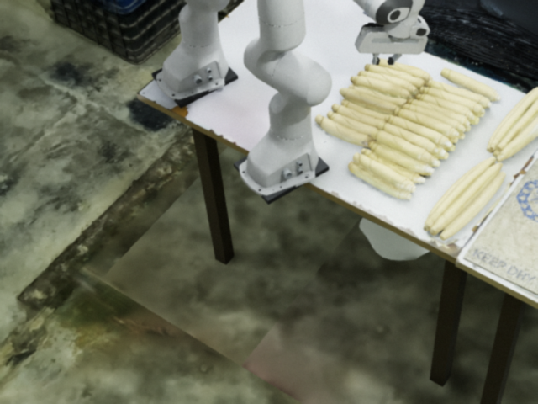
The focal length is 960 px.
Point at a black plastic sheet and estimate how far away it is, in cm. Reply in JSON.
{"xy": [508, 81], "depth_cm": 280.1}
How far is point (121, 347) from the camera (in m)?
3.330
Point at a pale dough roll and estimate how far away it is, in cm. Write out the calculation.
Pixel: (402, 183)
Edge pixels: (354, 154), (411, 189)
Span in the image = √((411 - 354)² + (189 - 154)²) = 67 px
True span ≈ 18.7 cm
Depth = focal length × true span / span in the image = 960 × 18.7 / 67 = 267.9 cm
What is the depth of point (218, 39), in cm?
278.7
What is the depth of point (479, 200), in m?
2.499
